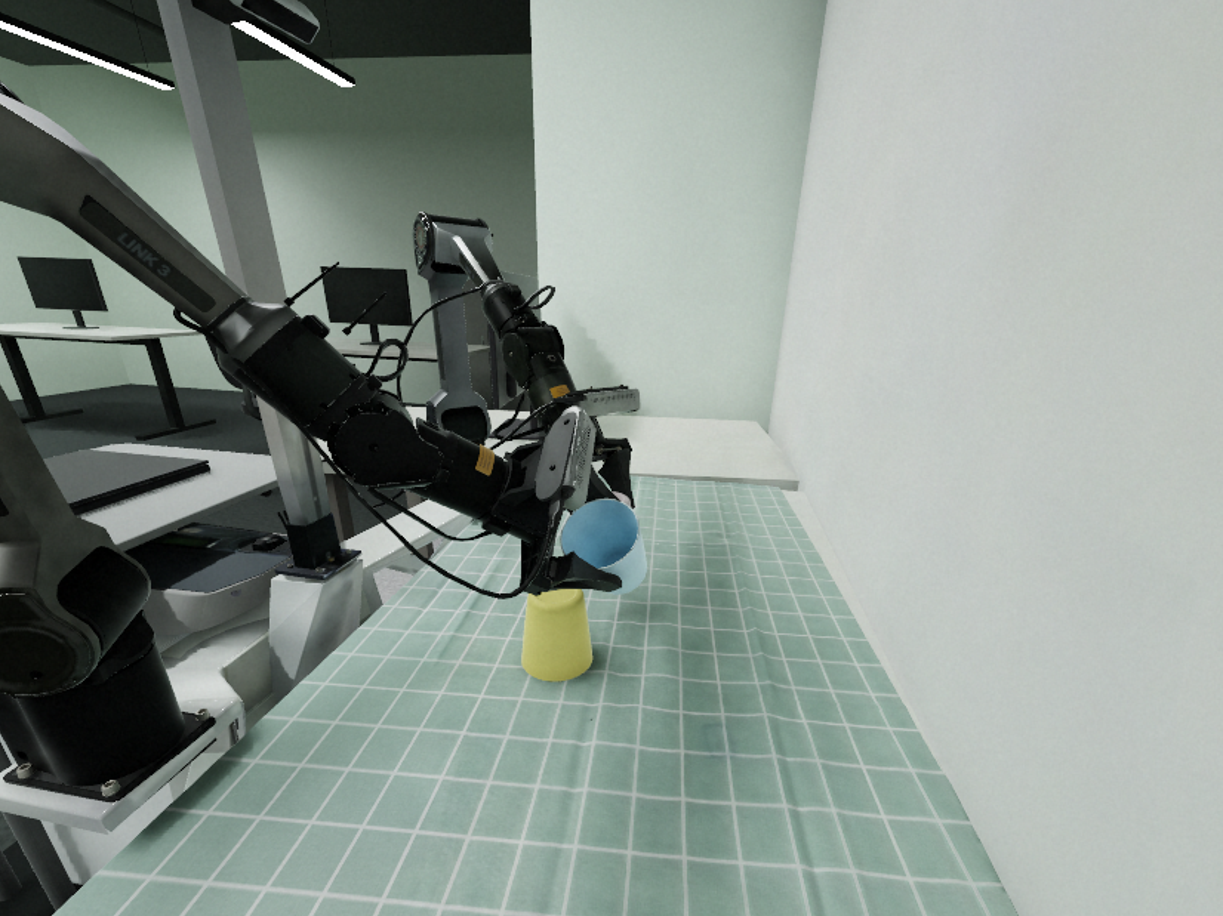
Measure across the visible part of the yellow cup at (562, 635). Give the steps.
Real size ≈ 6.5 cm
Edge pixels: (524, 635), (588, 635)
Size in the image = 588 - 524 = 64 px
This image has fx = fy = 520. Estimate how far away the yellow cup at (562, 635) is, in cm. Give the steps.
Distance from the camera = focal length × real size / size in the image = 520 × 6.5 / 64 = 52.8 cm
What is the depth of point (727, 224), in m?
1.540
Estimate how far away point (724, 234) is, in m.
1.551
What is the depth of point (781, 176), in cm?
147.7
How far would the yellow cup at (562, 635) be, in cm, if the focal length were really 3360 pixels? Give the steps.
Distance from the camera = focal length × real size / size in the image = 3360 × 6.5 / 64 = 341.2 cm
